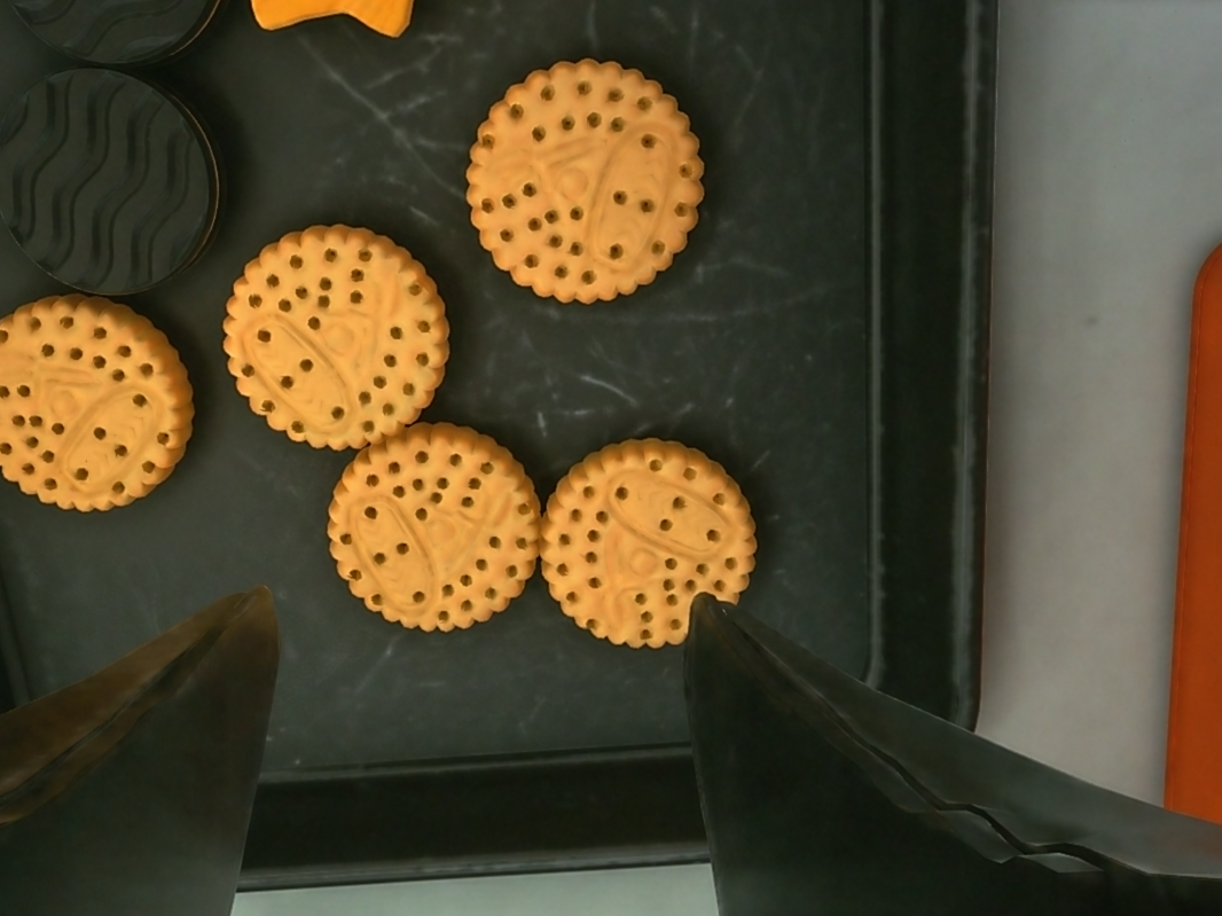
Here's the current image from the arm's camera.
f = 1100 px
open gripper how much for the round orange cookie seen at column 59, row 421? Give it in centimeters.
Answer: 4.8 cm
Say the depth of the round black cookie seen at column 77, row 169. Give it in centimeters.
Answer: 22.6 cm
